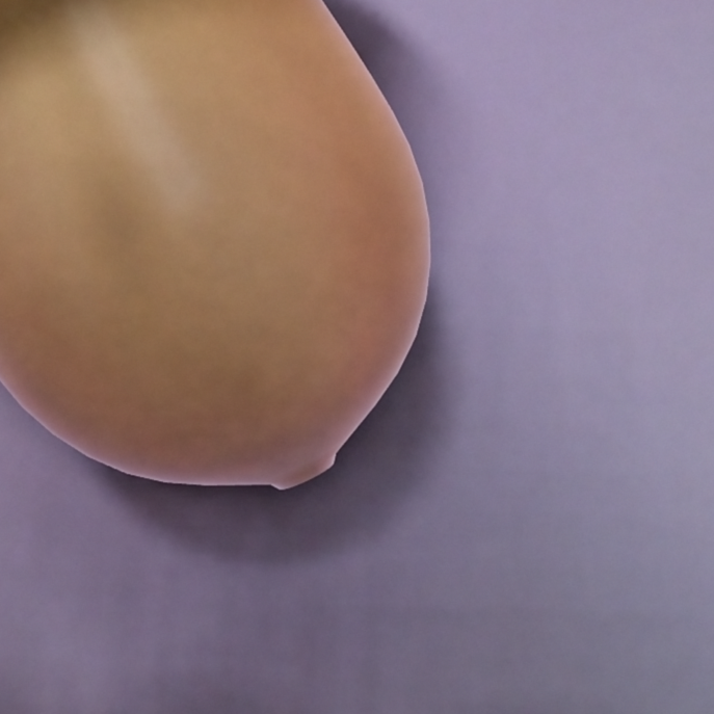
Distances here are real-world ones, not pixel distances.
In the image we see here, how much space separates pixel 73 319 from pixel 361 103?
0.093 ft

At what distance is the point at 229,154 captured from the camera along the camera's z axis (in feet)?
0.231

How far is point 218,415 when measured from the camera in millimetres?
76

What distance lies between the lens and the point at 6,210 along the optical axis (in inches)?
2.84

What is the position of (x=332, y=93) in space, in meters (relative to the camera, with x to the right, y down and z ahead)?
(-0.002, -0.021, 0.077)

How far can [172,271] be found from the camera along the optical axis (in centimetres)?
7.0

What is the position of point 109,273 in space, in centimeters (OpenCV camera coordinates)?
(-1.8, -0.6, 7.0)

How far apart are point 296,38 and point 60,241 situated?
0.079 feet

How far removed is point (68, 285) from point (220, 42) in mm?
21

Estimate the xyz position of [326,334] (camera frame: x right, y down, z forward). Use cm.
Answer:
(-0.2, -0.2, 7.6)

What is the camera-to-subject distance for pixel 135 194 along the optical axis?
69 millimetres

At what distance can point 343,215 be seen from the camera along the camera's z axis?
7.4cm

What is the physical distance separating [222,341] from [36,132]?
0.020 metres

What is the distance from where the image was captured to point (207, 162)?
0.230 ft

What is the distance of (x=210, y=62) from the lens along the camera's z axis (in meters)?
0.071

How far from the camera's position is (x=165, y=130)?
0.229 ft
